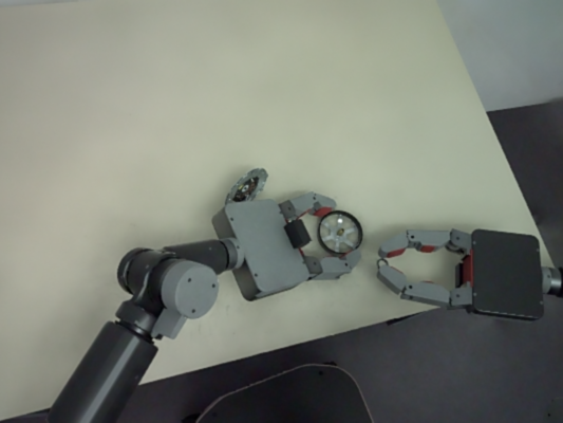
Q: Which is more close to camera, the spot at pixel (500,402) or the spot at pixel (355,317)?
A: the spot at pixel (355,317)
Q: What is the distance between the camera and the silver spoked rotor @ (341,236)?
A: 36.4 in
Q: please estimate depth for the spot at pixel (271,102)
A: 40.2 in
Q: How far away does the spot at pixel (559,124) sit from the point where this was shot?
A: 85.4 in
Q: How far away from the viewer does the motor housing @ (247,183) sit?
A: 33.7 in
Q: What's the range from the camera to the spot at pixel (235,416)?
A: 51.3 in
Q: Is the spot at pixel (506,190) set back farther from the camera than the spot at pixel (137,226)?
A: yes
